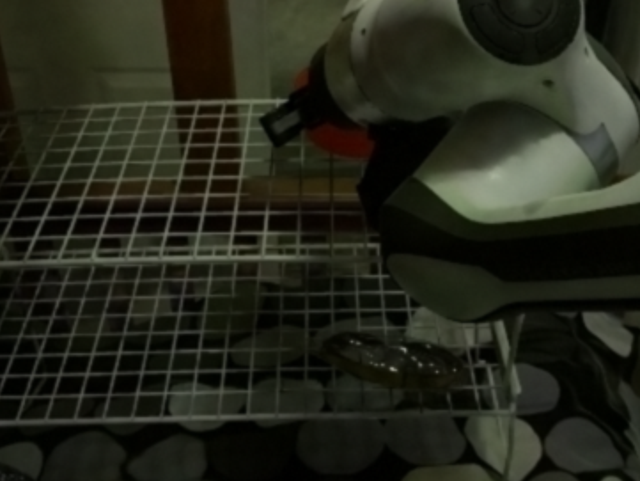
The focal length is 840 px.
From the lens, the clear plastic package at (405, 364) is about 78.4 centimetres away.
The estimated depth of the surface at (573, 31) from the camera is 43.5 centimetres.
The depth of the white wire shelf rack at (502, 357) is 80.7 centimetres.
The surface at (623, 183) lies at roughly 36.6 centimetres from the camera.
